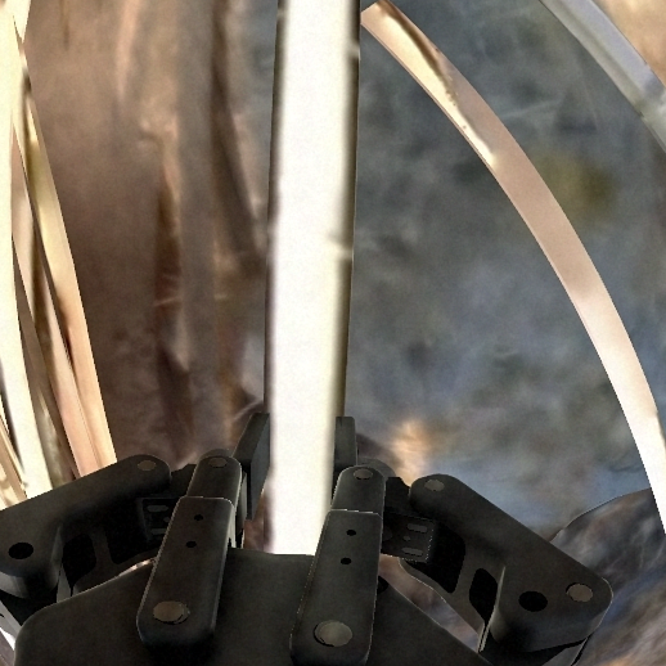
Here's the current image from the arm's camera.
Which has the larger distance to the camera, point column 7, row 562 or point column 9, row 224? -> Point column 9, row 224
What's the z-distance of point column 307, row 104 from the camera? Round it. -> 13 centimetres
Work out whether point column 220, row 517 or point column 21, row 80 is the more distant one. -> Point column 21, row 80
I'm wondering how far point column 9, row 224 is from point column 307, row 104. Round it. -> 24 centimetres
